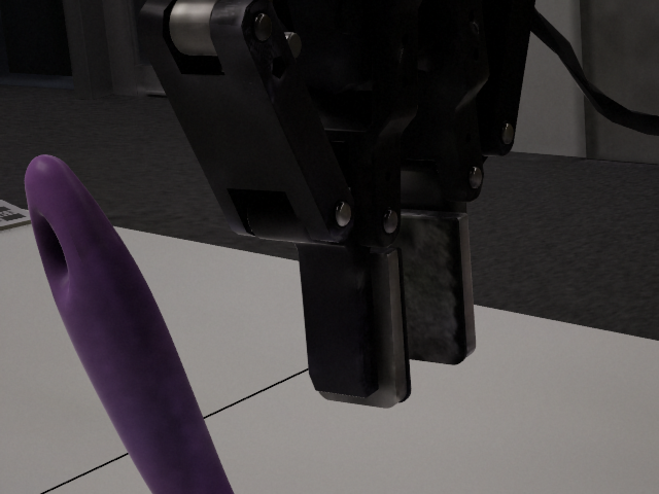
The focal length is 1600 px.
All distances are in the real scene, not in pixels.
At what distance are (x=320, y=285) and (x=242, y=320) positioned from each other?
0.862 m

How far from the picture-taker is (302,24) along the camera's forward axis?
0.329m

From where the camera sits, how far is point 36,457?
0.993 meters

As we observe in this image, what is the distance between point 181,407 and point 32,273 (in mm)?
987

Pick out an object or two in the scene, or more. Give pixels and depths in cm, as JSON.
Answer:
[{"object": "purple handled utensil", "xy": [134, 332], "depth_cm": 40.8}]

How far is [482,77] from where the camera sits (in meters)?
0.367

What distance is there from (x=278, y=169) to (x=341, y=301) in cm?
4.3

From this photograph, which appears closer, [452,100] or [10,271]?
[452,100]

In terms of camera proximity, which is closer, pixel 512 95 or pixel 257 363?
pixel 512 95

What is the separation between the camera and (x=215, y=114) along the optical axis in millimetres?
317

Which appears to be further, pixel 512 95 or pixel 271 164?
pixel 512 95

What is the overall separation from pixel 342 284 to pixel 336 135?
0.108 feet

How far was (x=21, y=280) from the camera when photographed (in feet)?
4.469

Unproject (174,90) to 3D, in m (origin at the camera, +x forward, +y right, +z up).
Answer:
(0.317, -0.031, 0.031)

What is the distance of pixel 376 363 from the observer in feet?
1.176

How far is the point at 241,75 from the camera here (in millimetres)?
305

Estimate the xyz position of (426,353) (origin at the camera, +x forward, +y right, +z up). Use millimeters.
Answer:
(390, 24, -26)

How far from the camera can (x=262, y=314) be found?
122.1cm
